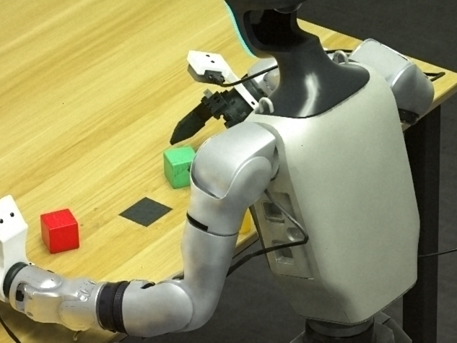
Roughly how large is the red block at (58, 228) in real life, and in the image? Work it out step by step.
True span ≈ 5.4 cm
Opposite edges: (55, 211), (64, 251)
Span in the image = sqrt((64 - 55)^2 + (251 - 211)^2) = 41 px
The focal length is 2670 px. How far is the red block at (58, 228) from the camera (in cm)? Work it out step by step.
Distance from the camera = focal length * true span / span in the image = 2670 * 5.4 / 41 = 351.7 cm
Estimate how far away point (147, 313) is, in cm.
324.3
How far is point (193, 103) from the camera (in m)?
3.85
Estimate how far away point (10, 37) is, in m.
4.03
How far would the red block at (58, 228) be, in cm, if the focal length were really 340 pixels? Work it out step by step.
Distance from the camera = focal length * true span / span in the image = 340 * 5.4 / 41 = 44.8 cm
